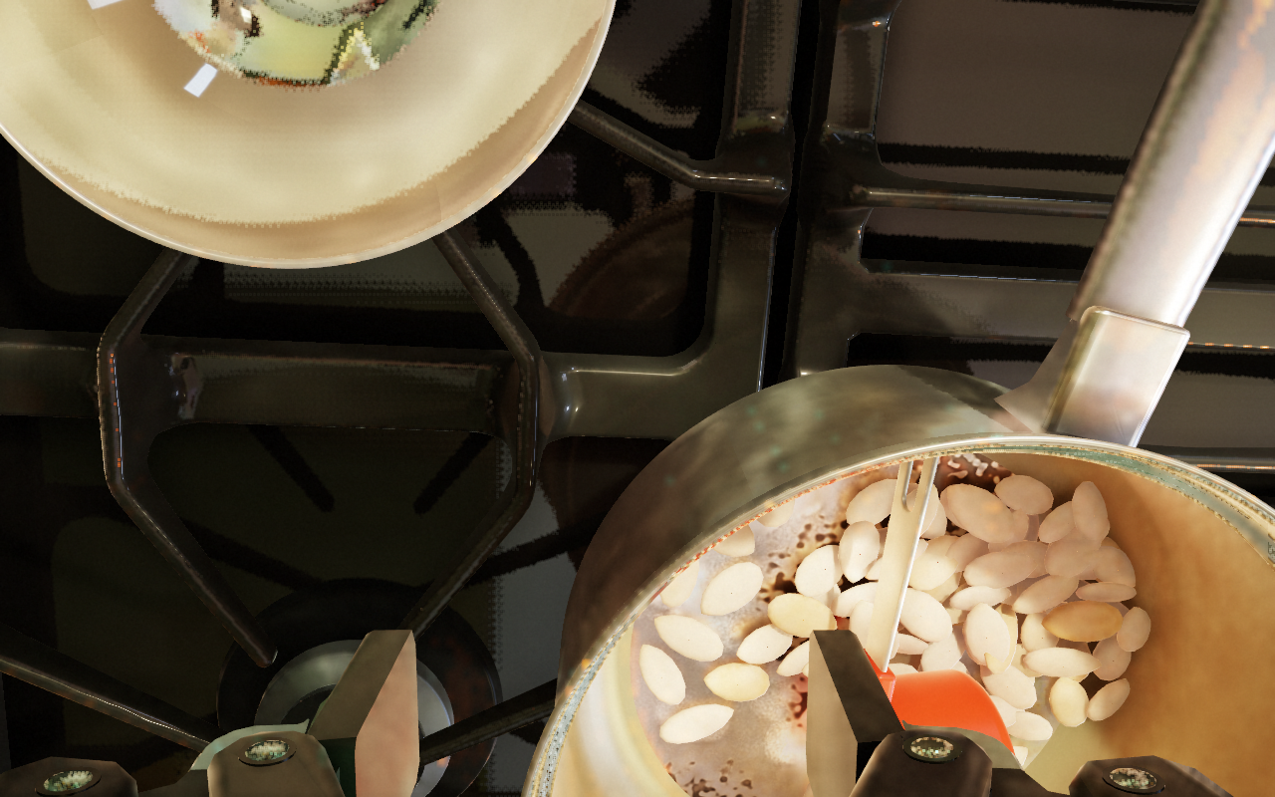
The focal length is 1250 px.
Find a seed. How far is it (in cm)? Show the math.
Pixel: (680, 629)
Edge pixels: (654, 620), (722, 654)
Size in pixels = sqrt((722 - 654)**2 + (654 - 620)**2) = 76 px
Real size ~ 2.0 cm
Depth = focal length * real size / size in pixels = 1250 * 2.0 / 76 = 32.9 cm
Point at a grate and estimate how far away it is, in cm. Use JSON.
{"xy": [869, 289], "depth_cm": 33.0}
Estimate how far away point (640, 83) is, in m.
0.337
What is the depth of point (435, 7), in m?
0.270
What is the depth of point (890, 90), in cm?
34.3
